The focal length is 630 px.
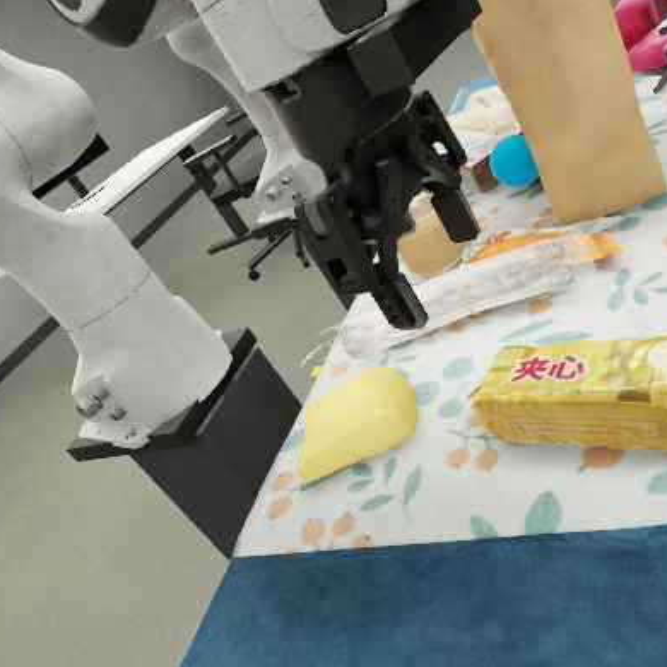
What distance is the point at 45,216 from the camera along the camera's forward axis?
0.62 m

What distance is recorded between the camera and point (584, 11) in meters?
0.50

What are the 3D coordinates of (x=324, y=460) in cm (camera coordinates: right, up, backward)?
(-0.6, -9.8, -51.4)

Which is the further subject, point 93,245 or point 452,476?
point 93,245

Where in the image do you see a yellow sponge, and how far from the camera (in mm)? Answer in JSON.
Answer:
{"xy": [380, 411], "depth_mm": 498}

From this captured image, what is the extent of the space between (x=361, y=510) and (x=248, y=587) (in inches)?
3.86

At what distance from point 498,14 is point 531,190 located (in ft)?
0.83

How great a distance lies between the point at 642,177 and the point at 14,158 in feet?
1.96

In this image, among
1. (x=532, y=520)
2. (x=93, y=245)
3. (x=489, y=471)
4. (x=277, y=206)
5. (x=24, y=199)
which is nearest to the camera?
(x=532, y=520)

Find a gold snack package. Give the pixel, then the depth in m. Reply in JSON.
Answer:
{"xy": [554, 389], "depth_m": 0.391}

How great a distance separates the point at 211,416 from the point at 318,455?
0.24 metres

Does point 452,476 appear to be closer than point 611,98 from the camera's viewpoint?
Yes

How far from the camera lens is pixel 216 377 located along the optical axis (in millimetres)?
734

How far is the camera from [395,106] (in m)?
0.32

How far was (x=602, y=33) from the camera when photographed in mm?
505

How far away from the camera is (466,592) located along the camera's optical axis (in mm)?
383

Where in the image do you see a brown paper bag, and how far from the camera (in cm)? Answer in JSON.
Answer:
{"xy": [565, 45], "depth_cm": 52.2}

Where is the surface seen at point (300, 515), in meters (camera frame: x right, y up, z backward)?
(-0.025, -0.138, -0.512)

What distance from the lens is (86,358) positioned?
2.341 ft

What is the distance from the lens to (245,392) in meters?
0.77
